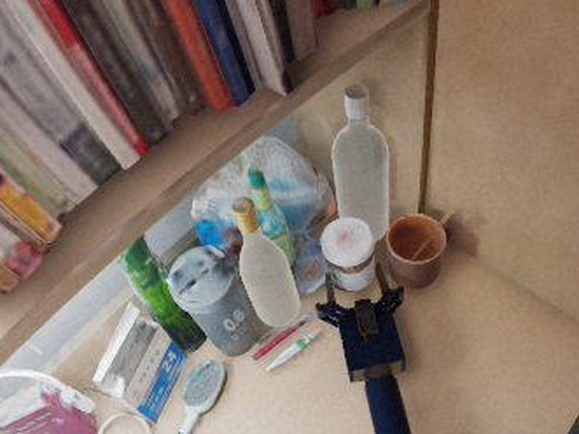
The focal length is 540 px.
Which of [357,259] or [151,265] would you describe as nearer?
[151,265]

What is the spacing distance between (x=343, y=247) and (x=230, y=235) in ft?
0.592

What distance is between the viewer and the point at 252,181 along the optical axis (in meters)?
0.747

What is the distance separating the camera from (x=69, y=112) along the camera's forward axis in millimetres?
391

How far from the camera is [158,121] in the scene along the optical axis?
0.459 meters

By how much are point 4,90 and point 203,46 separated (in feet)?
0.538

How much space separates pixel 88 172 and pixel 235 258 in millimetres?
470

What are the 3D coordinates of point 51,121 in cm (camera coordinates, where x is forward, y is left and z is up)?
(38.3, 18.3, 7.3)

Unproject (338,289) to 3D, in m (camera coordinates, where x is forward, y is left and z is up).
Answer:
(0.889, -0.081, -0.121)

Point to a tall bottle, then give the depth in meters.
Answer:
[259, 251], 0.730 meters

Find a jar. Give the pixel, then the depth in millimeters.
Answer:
(340, 275), 842 millimeters

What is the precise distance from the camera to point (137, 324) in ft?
2.497

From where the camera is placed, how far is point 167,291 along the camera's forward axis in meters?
0.767

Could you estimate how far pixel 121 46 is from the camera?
0.391m

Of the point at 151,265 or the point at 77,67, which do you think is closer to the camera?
the point at 77,67

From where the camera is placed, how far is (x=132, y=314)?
28.94 inches

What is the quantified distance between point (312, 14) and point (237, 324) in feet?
1.511

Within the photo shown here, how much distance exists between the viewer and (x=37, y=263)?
408mm
